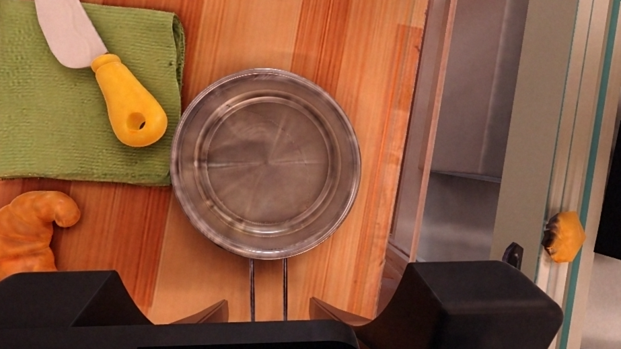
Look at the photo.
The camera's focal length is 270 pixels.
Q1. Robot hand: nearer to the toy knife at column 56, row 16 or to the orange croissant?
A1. the orange croissant

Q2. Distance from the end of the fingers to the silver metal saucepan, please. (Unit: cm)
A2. 7 cm

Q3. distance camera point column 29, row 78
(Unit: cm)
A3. 16 cm

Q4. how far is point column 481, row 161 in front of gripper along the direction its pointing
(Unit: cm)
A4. 22 cm

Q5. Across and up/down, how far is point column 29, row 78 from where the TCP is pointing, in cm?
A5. 14 cm to the left, 11 cm up

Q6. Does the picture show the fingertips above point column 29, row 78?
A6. no

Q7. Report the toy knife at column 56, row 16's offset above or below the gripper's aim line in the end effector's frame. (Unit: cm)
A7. 15 cm up

